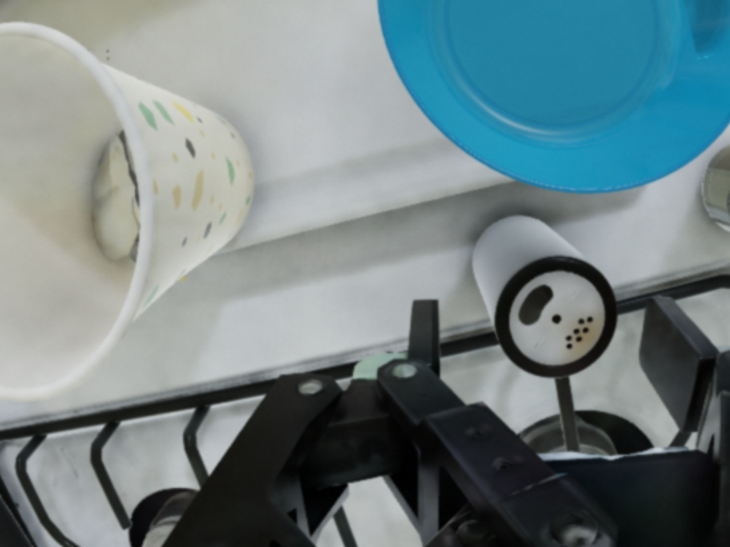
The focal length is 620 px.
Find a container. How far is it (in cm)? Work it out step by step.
Pixel: (530, 304)
Endpoints: (497, 339), (581, 255)
Size in the image = √((581 - 497)² + (339 - 255)²) = 119 px
True size ≈ 3.6 cm
Distance from the camera = focal length · true size / size in the image = 620 · 3.6 / 119 = 18.8 cm
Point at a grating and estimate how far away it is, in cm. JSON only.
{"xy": [229, 395], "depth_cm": 28.5}
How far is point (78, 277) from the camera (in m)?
0.183
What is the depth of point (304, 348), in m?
0.281
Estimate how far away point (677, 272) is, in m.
0.275
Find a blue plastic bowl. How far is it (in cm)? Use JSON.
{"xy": [613, 71], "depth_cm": 21.3}
